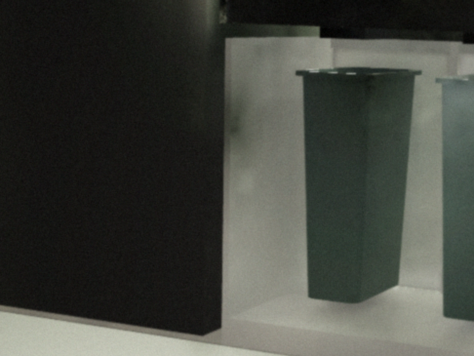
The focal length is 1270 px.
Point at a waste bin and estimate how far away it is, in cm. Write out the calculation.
Location: (362, 195)
Edges: (358, 67), (358, 303)
Apparent size = 303 - 67 = 236 px
True size ~ 62.2 cm
Depth = focal length * true size / apparent size = 1270 * 62.2 / 236 = 334.7 cm
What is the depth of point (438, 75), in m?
3.562
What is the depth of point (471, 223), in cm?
314.2
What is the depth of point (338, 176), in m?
3.288
